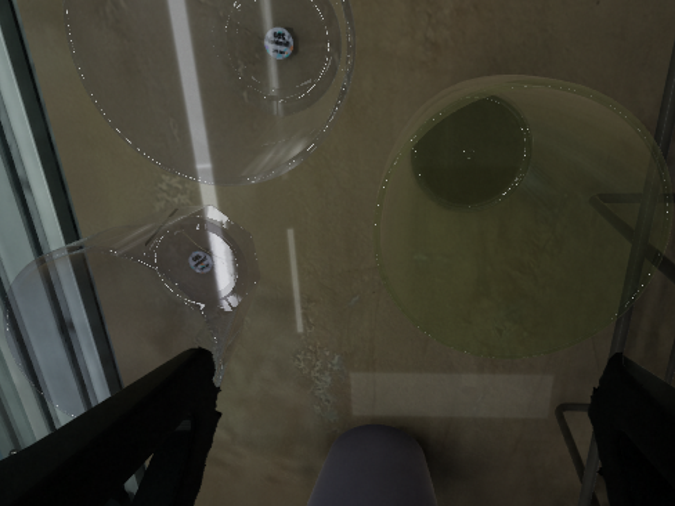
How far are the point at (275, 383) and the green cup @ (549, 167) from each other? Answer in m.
It's about 0.194m.
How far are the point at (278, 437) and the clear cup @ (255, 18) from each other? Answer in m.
It's about 0.236m.
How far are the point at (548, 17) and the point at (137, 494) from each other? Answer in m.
It's about 0.226m.
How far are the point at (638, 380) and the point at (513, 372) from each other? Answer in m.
It's about 0.216m.
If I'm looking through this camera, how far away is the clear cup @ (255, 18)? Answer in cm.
Around 22.1cm.
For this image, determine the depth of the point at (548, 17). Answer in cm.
Somewhere near 21.3cm.
